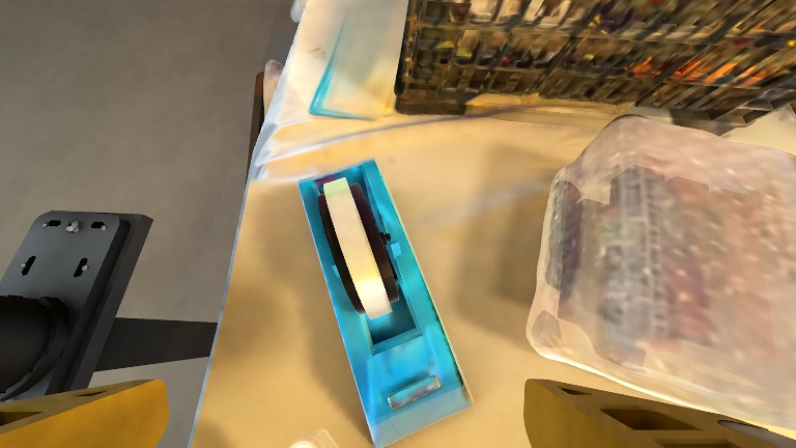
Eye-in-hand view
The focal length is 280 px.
1. I'm aiming for the dark green plastic crate at (434, 20): left or right from here?
right
2. Do we move right or left to line up with pixel (333, 263)?
left
3. Distance the end effector must still advance to draw even with the dark green plastic crate at (434, 20), in m?
0.166m
4. In which direction and by how much should the end effector translate sideways to align with pixel (167, 336), in m?
left 0.231m
5. sideways offset pixel (27, 287) vs gripper
Report lengths in m.
left 0.262m
6. Where does the dark green plastic crate at (434, 20) lie vertically with respect to the gripper's line of approach, according to the wrist camera, in m?
up 0.183m
